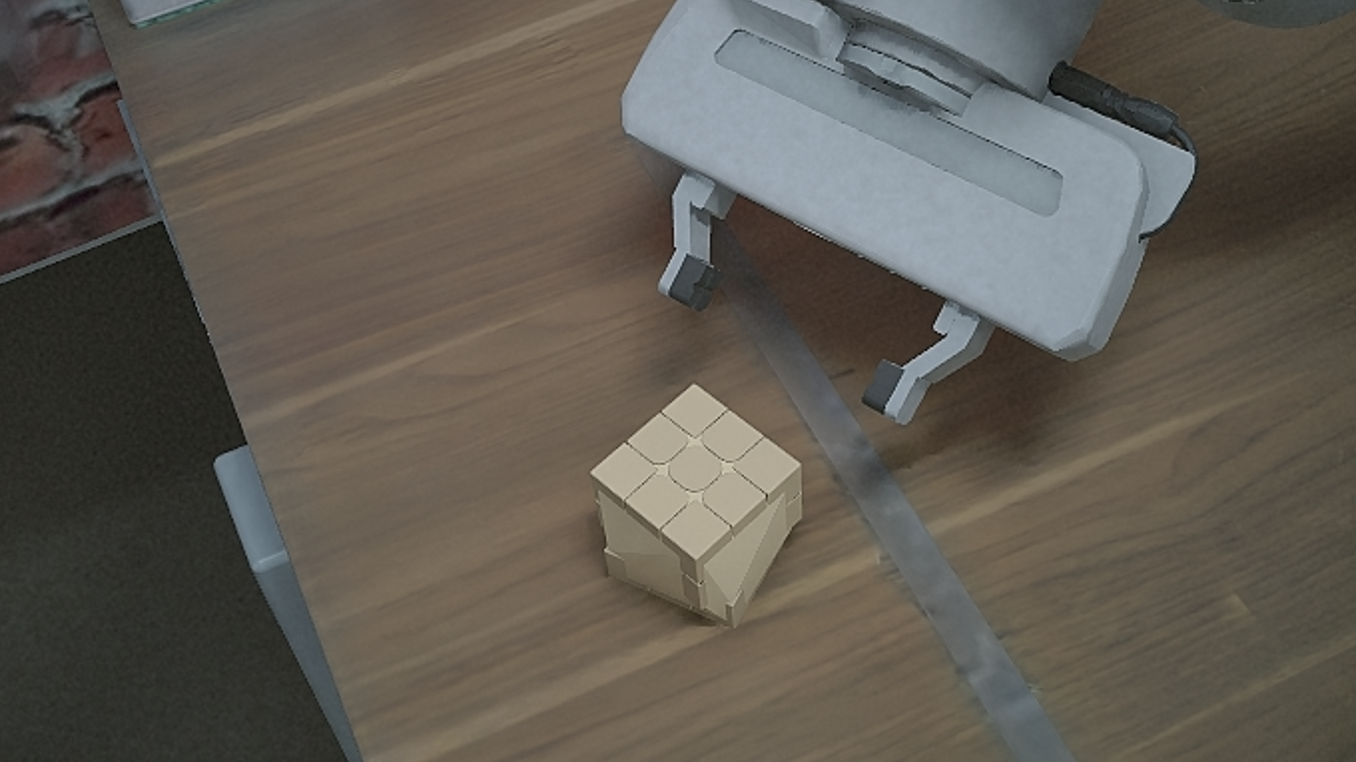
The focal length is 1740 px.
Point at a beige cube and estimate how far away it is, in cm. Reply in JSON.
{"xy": [700, 483], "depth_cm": 62.8}
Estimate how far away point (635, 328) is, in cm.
74.7
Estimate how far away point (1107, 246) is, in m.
0.577
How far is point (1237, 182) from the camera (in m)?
0.767
